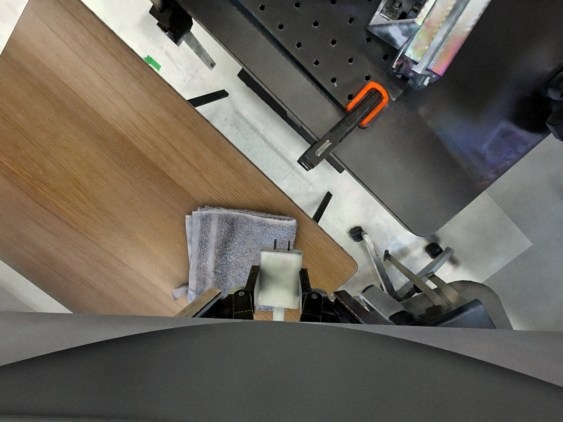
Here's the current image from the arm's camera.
- Let me check the distance from the white charger at pixel [283, 290] to the spot at [468, 217]. Measure in centimeters.
- 124.4 cm
- Compared to the spot at [465, 26], how much farther from the lens is the spot at [126, 247], in centimeters?
- 20.4 cm
- The white charger at pixel [283, 290] further away than the spot at [501, 240]?
- no
- How far from the camera would you say the spot at [174, 297] is, in centimeters?
- 35.9 cm
